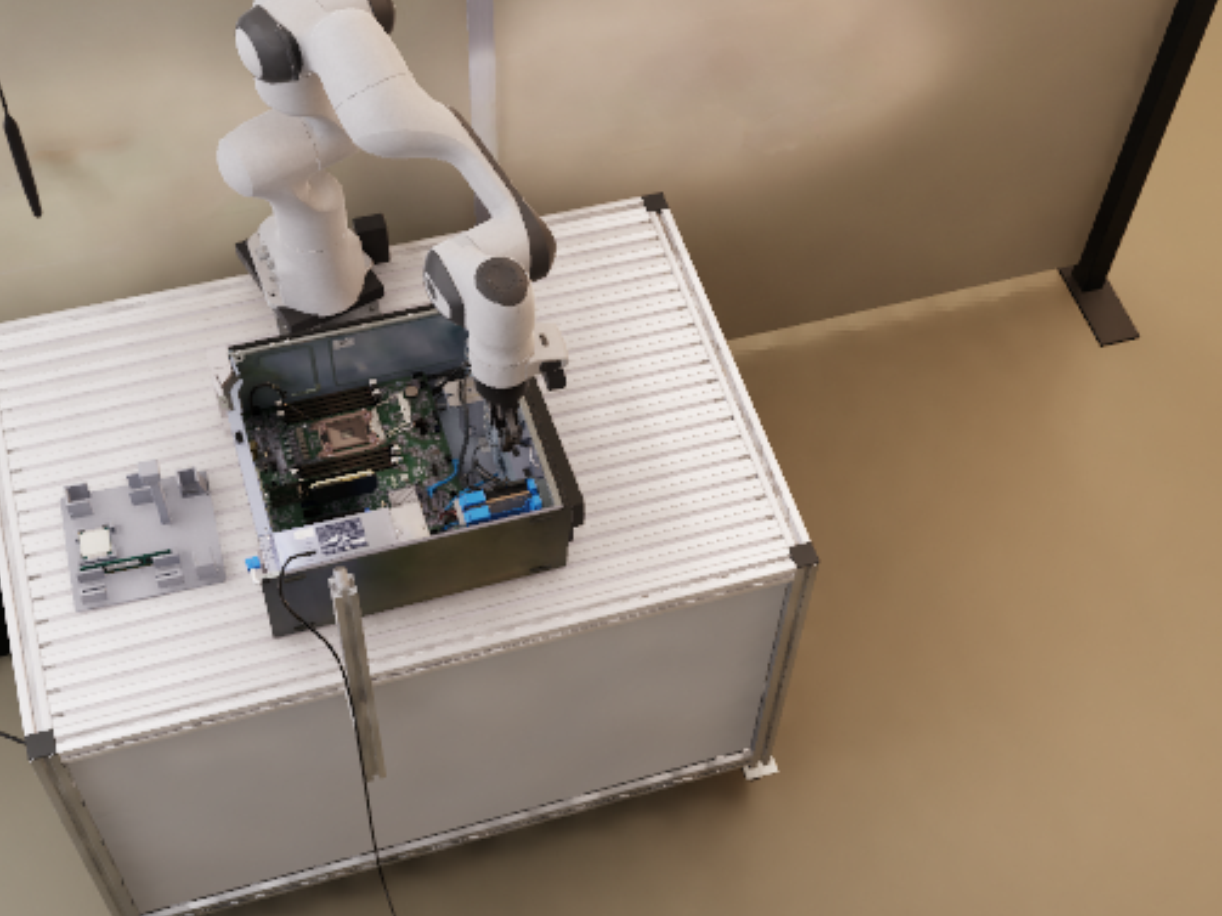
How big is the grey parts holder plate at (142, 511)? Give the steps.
Real span ≈ 22.5 cm
Opposite edges: (65, 545), (215, 515)
Apparent span = sqrt((215 - 65)^2 + (545 - 515)^2) = 153 px
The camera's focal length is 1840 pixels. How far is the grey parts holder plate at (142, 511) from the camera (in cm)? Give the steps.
Depth = focal length * real span / apparent span = 1840 * 22.5 / 153 = 270.6 cm
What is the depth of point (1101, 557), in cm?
388.9
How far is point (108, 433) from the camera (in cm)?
290.0
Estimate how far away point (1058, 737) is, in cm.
365.1
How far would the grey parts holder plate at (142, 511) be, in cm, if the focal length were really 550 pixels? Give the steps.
Depth = focal length * real span / apparent span = 550 * 22.5 / 153 = 80.9 cm
